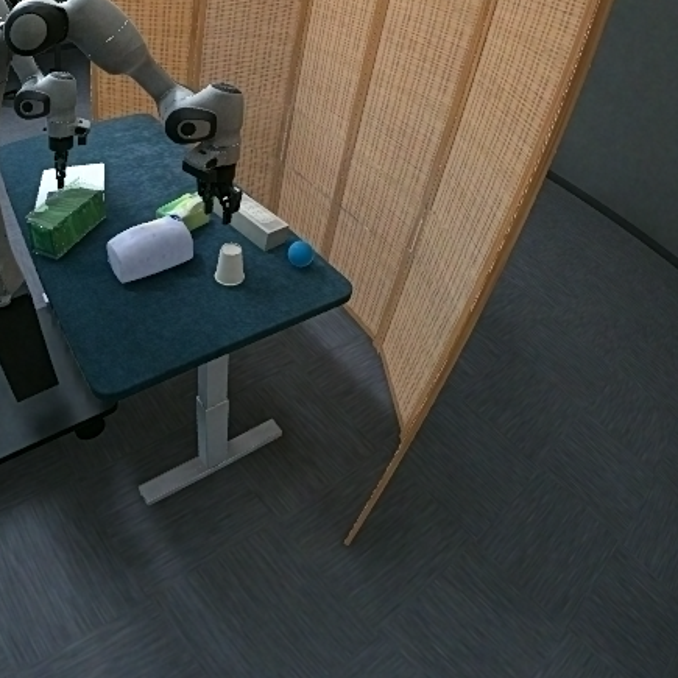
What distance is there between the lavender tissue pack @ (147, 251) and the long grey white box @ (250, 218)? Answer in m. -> about 0.32 m
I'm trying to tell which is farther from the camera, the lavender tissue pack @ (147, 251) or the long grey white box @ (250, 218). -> the long grey white box
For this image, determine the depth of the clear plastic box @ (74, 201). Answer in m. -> about 1.14 m
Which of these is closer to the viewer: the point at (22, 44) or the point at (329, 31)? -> the point at (22, 44)
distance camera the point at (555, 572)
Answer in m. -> about 1.57 m
